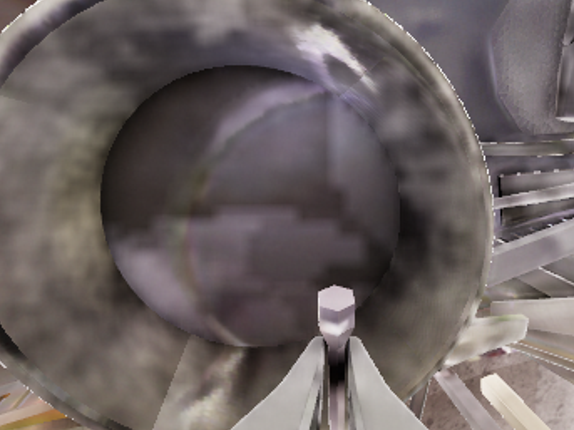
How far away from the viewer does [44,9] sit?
10.6 centimetres

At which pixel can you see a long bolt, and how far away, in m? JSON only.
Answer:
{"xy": [337, 313], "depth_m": 0.087}

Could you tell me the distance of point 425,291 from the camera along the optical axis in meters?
0.172

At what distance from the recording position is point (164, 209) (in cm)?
19.6

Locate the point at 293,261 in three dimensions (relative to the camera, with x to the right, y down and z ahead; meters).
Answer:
(0.006, 0.031, 0.210)

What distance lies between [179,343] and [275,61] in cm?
16.9

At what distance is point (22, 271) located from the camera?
141mm

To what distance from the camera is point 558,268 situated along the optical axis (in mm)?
425

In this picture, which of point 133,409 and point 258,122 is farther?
point 258,122

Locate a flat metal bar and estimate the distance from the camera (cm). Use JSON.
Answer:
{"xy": [548, 181], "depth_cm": 28.2}

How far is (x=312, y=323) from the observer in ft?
0.727

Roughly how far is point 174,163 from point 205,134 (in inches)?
0.90

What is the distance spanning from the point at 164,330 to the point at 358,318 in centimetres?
12.1

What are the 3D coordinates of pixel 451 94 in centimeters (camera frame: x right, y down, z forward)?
(6.5, -4.8, 11.8)

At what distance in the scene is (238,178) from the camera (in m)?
0.195

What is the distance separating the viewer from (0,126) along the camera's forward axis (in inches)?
4.72

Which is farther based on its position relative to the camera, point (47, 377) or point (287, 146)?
point (287, 146)

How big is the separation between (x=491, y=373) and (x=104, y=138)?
1.318 metres

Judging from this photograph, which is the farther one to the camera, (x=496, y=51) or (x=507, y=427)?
(x=507, y=427)
